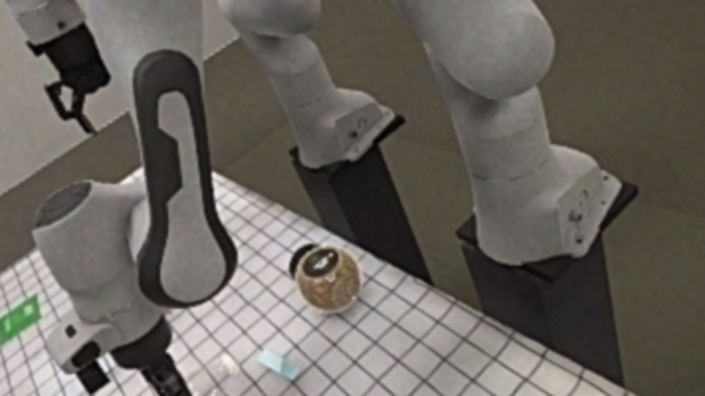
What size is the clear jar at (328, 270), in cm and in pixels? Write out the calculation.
Actual size ≈ 9.8 cm
Opposite edges: (328, 245), (328, 312)
Size in pixels = 312 - 245 = 67 px
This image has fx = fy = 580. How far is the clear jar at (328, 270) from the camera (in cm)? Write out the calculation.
Distance from the camera = focal length * actual size / size in pixels = 580 * 9.8 / 67 = 84.8 cm
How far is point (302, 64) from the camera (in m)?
1.077
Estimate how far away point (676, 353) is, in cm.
135.2
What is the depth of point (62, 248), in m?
0.583
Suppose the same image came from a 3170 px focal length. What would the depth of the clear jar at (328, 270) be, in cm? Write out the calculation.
Distance from the camera = focal length * actual size / size in pixels = 3170 * 9.8 / 67 = 463.7 cm
